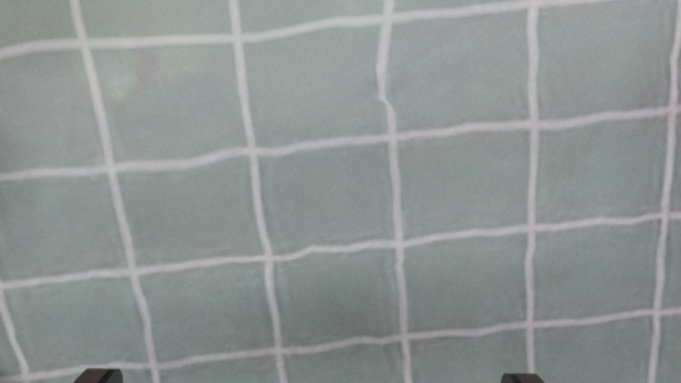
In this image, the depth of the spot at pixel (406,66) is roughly 20 cm.
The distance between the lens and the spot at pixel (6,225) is 21 cm.
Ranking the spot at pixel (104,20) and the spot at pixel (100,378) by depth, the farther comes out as the spot at pixel (104,20).
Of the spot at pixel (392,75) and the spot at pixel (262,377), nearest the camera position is the spot at pixel (392,75).
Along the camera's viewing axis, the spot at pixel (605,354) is 24 cm out.
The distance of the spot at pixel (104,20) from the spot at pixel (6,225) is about 8 cm.
